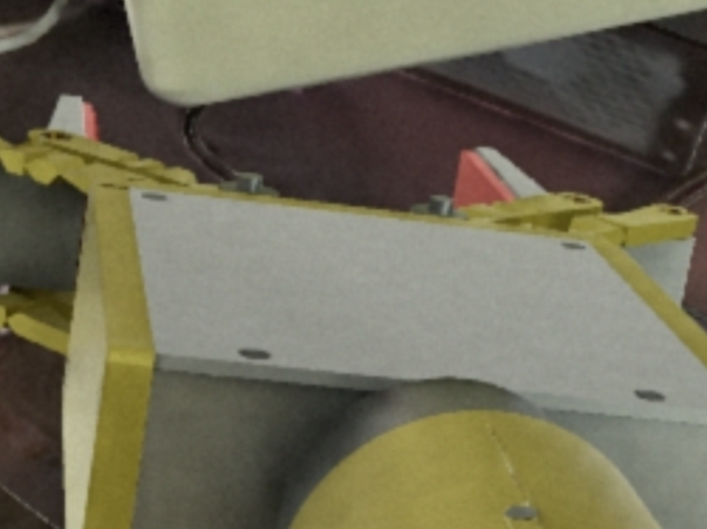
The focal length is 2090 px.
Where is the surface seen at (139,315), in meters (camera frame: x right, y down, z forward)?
(-0.028, 0.007, 0.277)

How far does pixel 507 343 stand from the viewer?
0.955 feet

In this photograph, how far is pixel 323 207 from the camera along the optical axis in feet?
1.158

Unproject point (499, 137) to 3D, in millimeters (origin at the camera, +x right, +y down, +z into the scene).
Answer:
(55, -48, 790)

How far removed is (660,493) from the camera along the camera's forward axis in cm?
27.8

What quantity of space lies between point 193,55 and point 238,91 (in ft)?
0.110

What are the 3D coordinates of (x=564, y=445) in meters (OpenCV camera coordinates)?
(0.024, 0.021, 0.243)

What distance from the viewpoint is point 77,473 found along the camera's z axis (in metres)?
0.291

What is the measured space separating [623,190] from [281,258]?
480 mm

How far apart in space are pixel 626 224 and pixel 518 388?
0.128 metres

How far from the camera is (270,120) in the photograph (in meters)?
0.791

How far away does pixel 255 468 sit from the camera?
269 mm

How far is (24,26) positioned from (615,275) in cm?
50.4

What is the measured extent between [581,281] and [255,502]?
8.3 cm

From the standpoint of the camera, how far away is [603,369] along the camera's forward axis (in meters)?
0.287

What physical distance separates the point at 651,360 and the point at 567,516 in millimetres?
80

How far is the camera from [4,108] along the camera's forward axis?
31.15 inches

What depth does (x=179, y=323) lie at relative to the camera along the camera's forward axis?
276 mm
